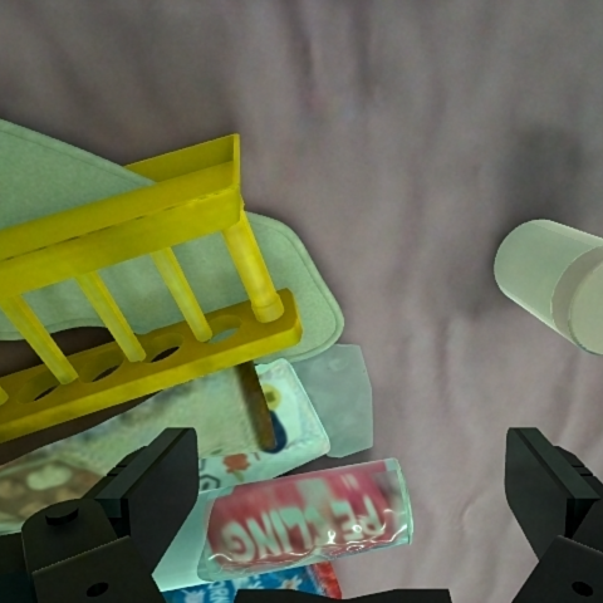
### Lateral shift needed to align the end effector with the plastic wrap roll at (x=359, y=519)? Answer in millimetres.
right: 2

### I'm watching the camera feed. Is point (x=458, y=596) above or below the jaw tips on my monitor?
Below.

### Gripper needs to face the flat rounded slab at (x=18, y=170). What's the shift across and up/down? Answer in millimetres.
left: 147, up: 90

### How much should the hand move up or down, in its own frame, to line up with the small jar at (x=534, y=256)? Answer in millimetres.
up: 51

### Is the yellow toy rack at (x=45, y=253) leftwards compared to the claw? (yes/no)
Yes.

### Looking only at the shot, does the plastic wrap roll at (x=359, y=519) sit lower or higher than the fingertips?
Lower.

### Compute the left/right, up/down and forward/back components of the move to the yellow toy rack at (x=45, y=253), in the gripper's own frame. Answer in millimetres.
left: 91, up: 56, forward: 11

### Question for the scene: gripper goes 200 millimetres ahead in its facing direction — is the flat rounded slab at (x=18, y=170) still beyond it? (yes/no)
No.

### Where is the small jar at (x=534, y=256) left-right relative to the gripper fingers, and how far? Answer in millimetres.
right: 89

